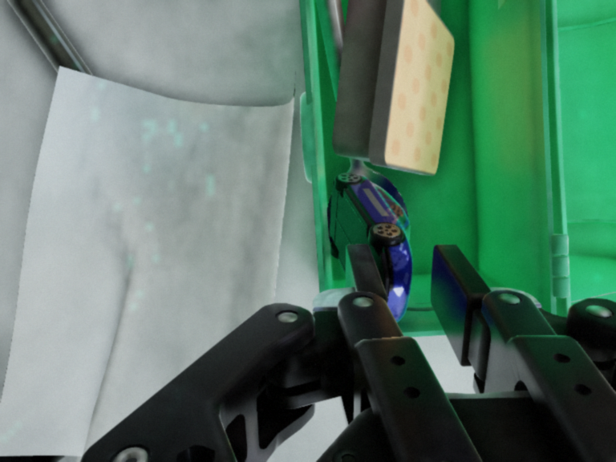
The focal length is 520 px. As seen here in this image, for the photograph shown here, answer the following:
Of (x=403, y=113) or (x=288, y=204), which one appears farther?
(x=288, y=204)

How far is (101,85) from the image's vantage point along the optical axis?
21.2 cm

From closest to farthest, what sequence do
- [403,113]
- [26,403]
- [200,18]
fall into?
[403,113], [26,403], [200,18]

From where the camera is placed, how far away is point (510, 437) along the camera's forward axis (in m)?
0.09

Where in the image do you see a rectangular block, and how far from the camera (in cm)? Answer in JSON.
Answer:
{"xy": [403, 140], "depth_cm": 17.7}

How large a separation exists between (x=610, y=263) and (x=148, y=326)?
0.647ft

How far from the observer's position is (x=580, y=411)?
8.1cm

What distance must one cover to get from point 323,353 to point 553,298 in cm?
9.3

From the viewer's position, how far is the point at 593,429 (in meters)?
0.08

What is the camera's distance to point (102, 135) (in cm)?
21.0

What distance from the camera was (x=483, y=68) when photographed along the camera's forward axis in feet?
0.69

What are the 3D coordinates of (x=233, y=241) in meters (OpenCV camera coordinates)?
(-0.031, 0.005, 0.217)

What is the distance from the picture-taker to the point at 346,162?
228mm

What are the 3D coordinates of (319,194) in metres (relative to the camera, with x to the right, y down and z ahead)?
(0.004, -0.012, 0.175)

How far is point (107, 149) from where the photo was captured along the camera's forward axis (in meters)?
0.21

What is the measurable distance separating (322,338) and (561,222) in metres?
0.10

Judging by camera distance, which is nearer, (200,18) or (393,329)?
(393,329)

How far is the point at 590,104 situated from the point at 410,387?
0.19 meters
